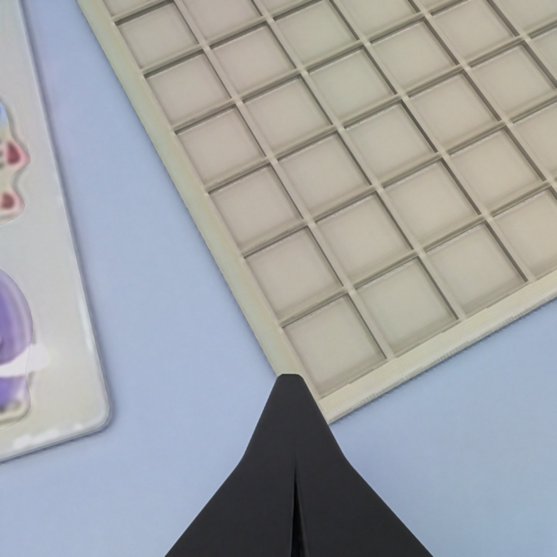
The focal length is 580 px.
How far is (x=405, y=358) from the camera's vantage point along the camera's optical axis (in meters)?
0.198

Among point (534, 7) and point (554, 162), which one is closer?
point (554, 162)

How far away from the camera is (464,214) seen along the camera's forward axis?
217mm

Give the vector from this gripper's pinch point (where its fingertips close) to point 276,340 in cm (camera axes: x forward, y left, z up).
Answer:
(7.8, 0.3, 0.3)

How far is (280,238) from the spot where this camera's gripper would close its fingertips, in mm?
98

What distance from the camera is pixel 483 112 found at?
0.230 m

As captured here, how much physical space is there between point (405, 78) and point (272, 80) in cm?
5.3

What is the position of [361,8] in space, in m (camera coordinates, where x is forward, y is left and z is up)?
(0.245, -0.035, 0.113)

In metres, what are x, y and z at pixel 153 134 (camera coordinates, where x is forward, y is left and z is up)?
(0.224, 0.048, 0.055)

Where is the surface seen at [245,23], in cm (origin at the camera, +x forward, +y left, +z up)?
(24.3, 1.4, 10.6)

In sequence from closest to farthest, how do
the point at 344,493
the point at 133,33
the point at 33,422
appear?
1. the point at 344,493
2. the point at 33,422
3. the point at 133,33

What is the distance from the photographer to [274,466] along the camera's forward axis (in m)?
0.083

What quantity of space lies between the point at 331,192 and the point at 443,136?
0.164 ft

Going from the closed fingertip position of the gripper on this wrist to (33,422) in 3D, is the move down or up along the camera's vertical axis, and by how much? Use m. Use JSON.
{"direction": "down", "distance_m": 0.023}

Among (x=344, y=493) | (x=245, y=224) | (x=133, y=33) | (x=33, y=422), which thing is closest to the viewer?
(x=344, y=493)

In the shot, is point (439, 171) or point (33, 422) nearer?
point (33, 422)

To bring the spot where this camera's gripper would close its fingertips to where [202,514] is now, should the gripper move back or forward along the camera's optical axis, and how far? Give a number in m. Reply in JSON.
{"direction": "back", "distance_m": 0.049}

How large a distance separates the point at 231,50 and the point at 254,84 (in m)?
0.019

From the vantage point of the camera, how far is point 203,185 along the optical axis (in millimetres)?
217

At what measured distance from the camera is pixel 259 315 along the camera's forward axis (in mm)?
202

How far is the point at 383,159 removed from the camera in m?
0.224

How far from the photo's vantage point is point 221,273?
0.211 metres

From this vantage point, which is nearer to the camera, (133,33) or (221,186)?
(221,186)

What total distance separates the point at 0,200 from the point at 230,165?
0.282 ft

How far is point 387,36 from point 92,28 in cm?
12.1

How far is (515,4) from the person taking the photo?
245 mm

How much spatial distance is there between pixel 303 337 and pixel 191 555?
0.459 ft
